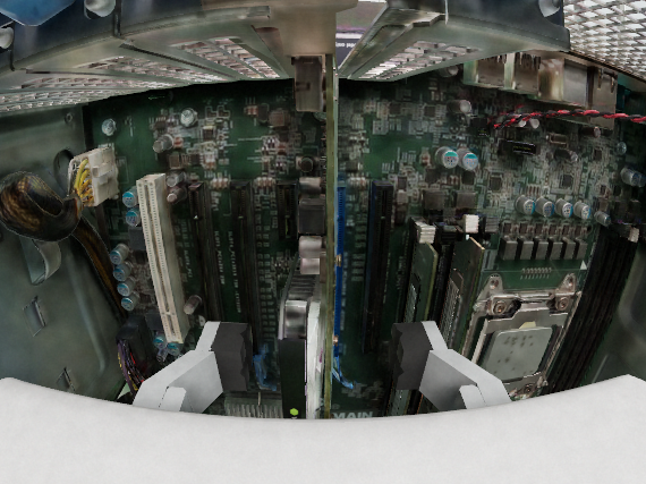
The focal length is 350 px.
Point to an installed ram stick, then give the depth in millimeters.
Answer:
(427, 273), 139 millimeters

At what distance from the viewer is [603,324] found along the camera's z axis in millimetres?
185

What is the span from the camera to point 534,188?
0.155 meters

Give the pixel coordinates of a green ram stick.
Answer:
(464, 291)

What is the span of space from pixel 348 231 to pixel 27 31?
14.3 cm

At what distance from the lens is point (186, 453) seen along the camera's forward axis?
0.057 metres

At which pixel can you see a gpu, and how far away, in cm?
[312, 332], 9.8 cm

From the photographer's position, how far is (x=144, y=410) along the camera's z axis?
6.6 centimetres

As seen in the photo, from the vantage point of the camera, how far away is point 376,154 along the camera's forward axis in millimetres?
149

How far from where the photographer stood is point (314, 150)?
14.7 centimetres

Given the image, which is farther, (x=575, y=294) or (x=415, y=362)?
(x=575, y=294)

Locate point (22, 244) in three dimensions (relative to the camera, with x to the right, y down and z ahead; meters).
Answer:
(-0.119, 0.000, 0.105)

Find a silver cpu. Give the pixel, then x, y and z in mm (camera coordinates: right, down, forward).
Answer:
[510, 363], at (115, 73, 186)

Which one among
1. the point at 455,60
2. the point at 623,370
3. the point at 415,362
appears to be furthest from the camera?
the point at 623,370

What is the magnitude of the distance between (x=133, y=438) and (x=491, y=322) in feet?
0.575

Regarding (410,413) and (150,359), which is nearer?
(150,359)

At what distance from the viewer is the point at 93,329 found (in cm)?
15.3

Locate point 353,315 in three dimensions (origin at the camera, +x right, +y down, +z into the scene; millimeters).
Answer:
(16, 38, 179)

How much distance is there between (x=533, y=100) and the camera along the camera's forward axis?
0.139m

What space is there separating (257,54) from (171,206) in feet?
0.346

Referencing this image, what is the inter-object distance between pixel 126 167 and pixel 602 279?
10.78 inches
